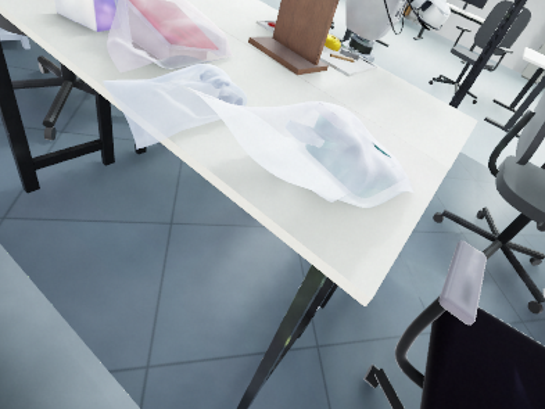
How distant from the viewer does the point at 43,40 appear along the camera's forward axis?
1.884 feet

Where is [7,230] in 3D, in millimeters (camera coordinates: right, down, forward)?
(-816, 63, 1189)

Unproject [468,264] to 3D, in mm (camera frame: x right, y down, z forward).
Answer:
(383, 112, 566)

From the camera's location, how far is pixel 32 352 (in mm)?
977

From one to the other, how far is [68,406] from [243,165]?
81.6cm

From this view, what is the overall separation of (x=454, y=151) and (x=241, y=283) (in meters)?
0.85

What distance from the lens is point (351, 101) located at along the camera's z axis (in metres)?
0.70

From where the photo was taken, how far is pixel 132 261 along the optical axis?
46.95 inches

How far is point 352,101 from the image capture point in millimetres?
705

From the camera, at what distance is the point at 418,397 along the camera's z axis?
104.6cm

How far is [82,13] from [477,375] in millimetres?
1067

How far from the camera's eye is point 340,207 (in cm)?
44.1

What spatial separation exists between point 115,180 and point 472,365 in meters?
1.37

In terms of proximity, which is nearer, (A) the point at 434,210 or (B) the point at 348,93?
(B) the point at 348,93

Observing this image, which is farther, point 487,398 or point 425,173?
point 487,398

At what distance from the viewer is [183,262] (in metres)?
1.22

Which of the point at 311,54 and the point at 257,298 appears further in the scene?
the point at 257,298
